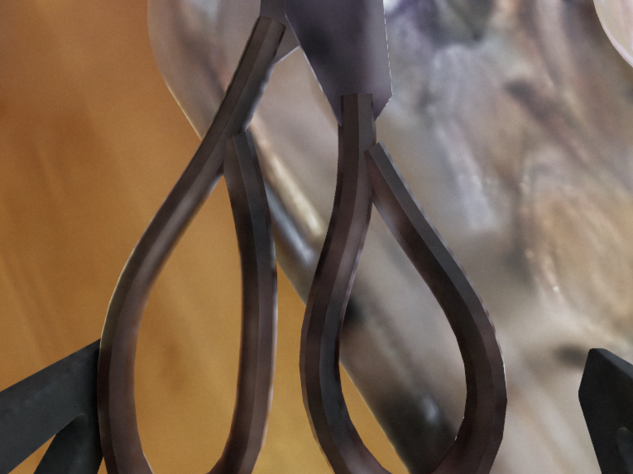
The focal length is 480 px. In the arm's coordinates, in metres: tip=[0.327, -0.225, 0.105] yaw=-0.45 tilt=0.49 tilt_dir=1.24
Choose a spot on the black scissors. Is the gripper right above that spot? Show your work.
Black scissors: at (345, 21)
Going straight down, the gripper lands at: (362, 318)
Gap right in the image ≈ -0.002 m
Gap up in the image ≈ 0.071 m
Image right, in the arm's axes = (cos(yaw), sin(yaw)) = (cos(-0.45), sin(-0.45)) = (0.900, -0.435)
Image up, in the arm's axes = (-sin(yaw), cos(yaw)) = (0.435, 0.900)
Move = gap right × image right + gap up × image up = -0.002 × (0.900, -0.435) + 0.071 × (0.435, 0.900) = (0.029, 0.065) m
New position = tip + move = (0.327, -0.225) + (0.029, 0.065) = (0.356, -0.160) m
Length of the move = √(0.029² + 0.065²) = 0.071 m
Lined up (within 0.02 m)? 0.071 ≥ 0.02, so no
